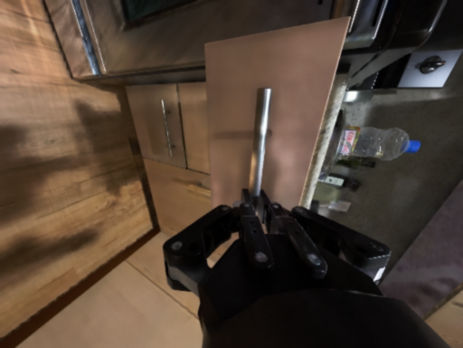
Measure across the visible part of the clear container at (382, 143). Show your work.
Real size ~ 10.5 cm
Edges: (381, 160), (383, 129)
Size in the image = sqrt((383 - 381)**2 + (160 - 129)**2) = 31 px
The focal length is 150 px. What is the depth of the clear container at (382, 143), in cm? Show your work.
Depth = focal length * real size / size in the image = 150 * 10.5 / 31 = 50.8 cm
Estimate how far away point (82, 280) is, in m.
0.716
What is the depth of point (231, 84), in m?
0.155
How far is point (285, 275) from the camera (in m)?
0.069
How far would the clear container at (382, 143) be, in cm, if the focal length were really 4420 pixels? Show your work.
Depth = focal length * real size / size in the image = 4420 * 10.5 / 31 = 1497.1 cm
